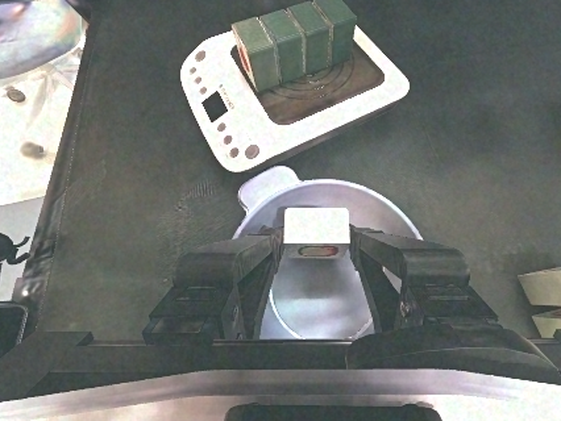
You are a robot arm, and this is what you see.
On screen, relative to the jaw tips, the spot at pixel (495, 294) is lower.
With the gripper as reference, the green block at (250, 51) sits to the left.
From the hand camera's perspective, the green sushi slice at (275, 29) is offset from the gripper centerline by 13.0 cm up.
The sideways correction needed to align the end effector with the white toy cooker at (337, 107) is 1.9 cm to the right.
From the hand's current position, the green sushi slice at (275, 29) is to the left.
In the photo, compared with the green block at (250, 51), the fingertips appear lower.
